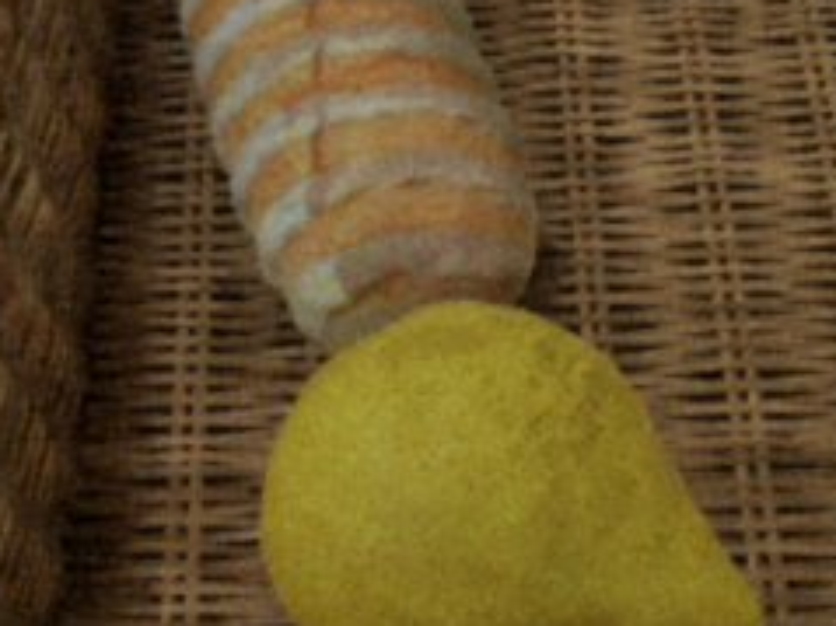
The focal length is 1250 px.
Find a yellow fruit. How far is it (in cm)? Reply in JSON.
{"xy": [515, 547], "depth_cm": 17.6}
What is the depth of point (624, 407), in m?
0.191
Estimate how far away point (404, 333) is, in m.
0.189
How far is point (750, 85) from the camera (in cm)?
28.9
